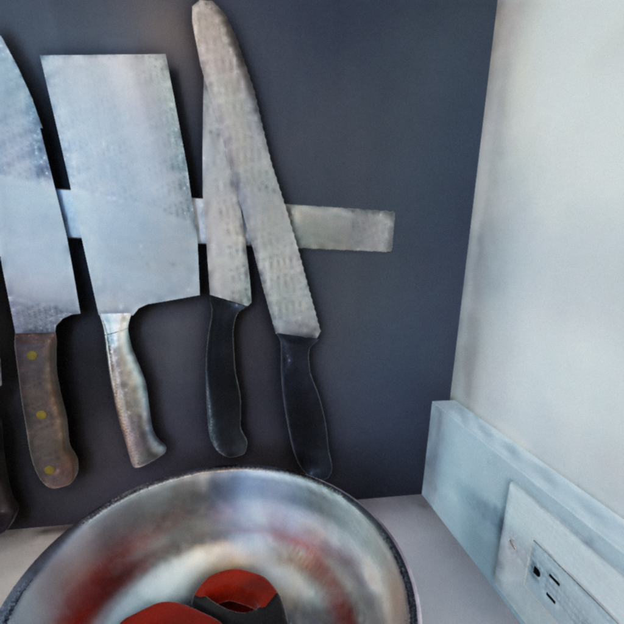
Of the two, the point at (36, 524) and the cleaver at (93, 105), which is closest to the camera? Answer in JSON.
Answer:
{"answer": "cleaver at (93, 105)"}
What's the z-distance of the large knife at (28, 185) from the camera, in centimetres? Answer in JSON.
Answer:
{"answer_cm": 26.2}
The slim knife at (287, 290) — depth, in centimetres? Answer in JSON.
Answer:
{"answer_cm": 31.3}
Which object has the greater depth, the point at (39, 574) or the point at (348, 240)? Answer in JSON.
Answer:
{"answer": "point at (348, 240)"}
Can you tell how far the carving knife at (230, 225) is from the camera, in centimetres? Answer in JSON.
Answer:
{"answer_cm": 29.6}
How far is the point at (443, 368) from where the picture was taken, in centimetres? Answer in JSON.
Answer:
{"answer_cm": 37.2}
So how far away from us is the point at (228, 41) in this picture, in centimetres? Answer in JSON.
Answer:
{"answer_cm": 27.2}
